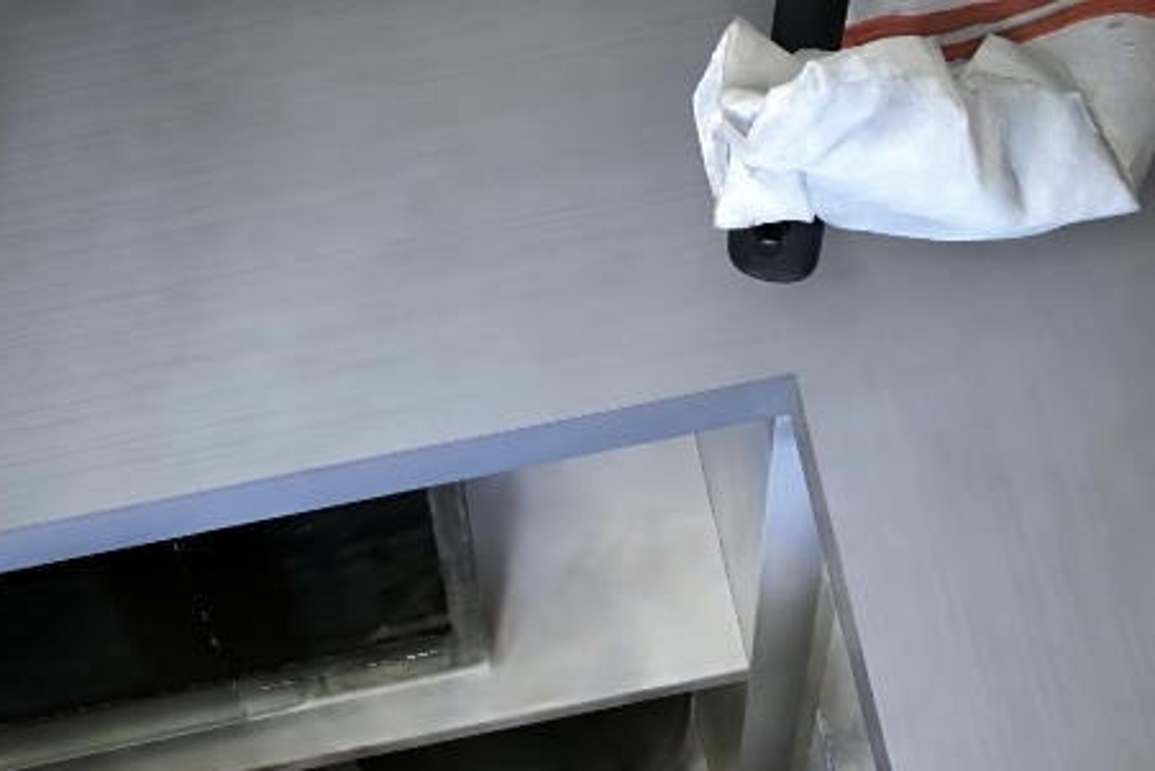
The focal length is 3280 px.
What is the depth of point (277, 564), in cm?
135.6
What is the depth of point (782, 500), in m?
1.342
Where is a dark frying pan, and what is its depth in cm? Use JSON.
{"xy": [797, 242], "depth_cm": 106.6}
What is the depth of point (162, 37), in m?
1.198
